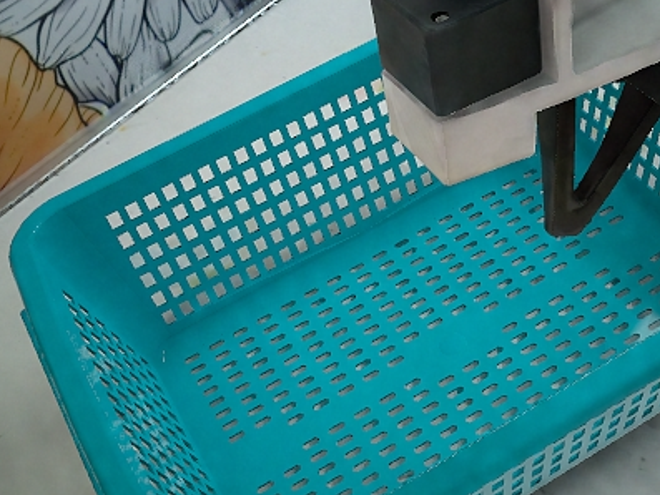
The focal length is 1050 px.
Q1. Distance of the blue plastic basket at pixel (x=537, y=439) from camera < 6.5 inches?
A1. No.

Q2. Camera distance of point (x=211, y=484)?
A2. 20.2 inches.

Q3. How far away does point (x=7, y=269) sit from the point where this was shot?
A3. 26.6 inches.

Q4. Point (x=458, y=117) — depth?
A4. 9.7 inches.

